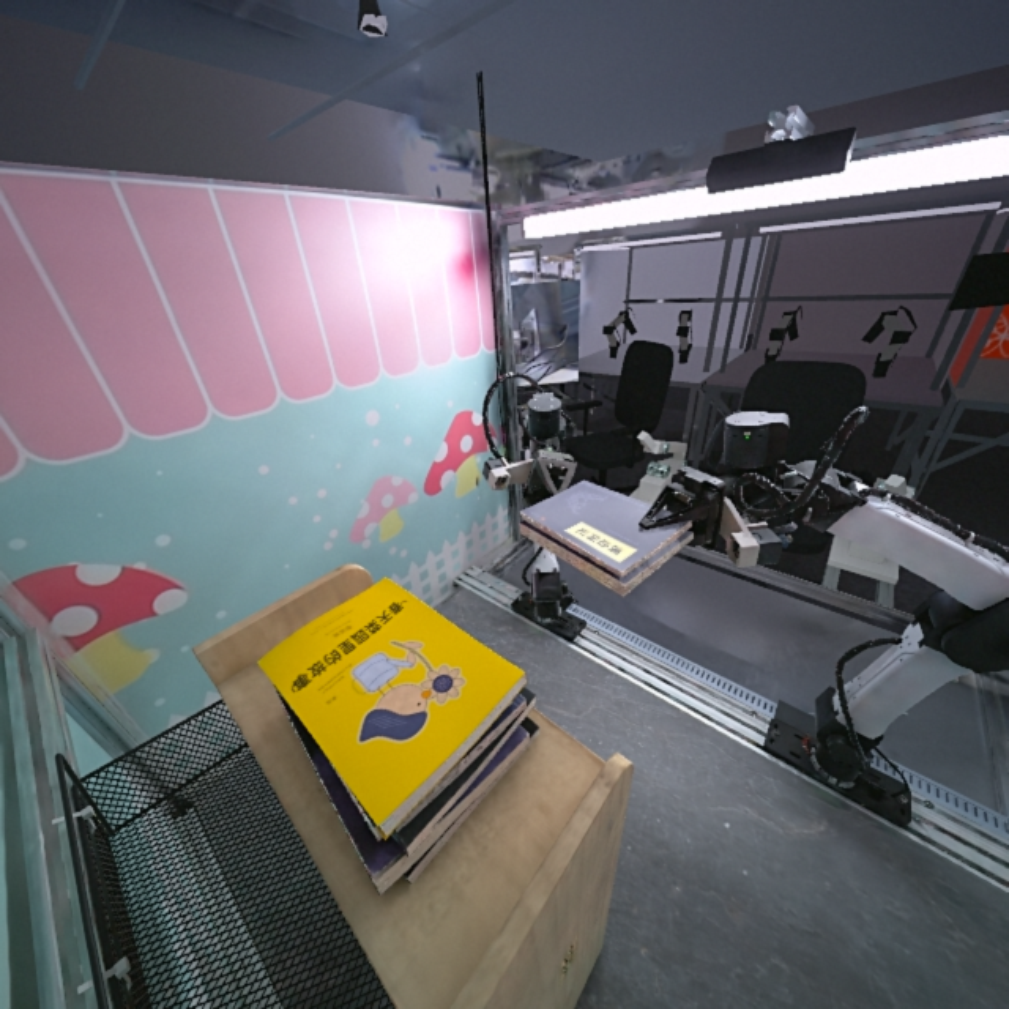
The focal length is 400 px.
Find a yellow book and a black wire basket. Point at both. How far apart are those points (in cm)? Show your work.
Yellow book: pixel (387, 658), depth ≈ 36.8 cm
Black wire basket: pixel (122, 913), depth ≈ 33.0 cm
Offset across the image ≈ 28.3 cm
Depth offset = 36.8 − 33.0 = 3.8 cm
Distance = √(offset across the image² + depth offset²) = √(28.3² + 3.8²) = 28.6 cm
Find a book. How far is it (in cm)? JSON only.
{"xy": [405, 837], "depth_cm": 27.5}
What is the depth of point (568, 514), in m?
0.56
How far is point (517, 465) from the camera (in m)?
0.69
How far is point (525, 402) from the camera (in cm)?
142.9
